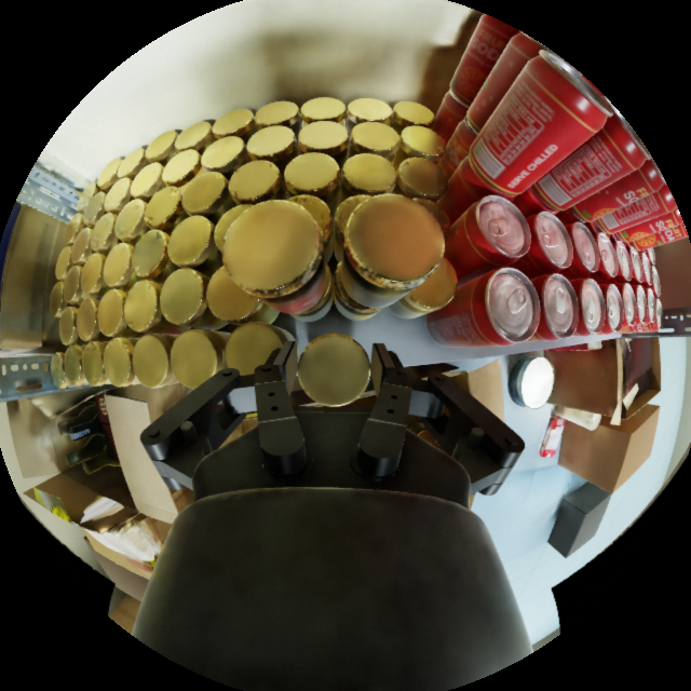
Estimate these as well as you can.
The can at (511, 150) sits 9.9 cm from the camera.
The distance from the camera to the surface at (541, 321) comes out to 15.1 cm.
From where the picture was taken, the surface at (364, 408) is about 9.2 cm away.
